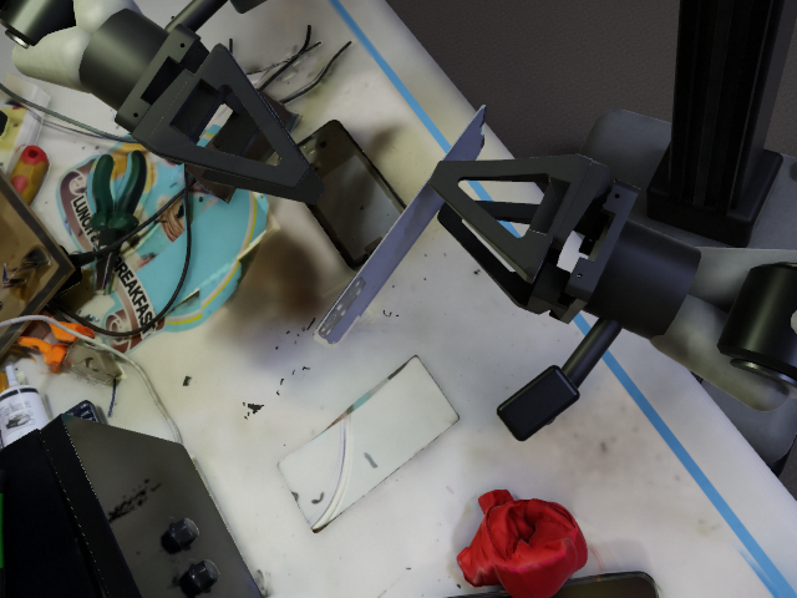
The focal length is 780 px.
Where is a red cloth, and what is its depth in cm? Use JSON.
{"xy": [532, 541], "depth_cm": 54.4}
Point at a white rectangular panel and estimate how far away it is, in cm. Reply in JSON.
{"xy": [410, 390], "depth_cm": 67.0}
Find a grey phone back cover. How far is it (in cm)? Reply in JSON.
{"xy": [366, 280], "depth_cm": 44.1}
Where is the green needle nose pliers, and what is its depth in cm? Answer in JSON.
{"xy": [111, 226], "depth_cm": 82.1}
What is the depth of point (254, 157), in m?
0.808
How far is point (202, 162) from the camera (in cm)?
41.3
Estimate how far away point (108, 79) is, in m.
0.446
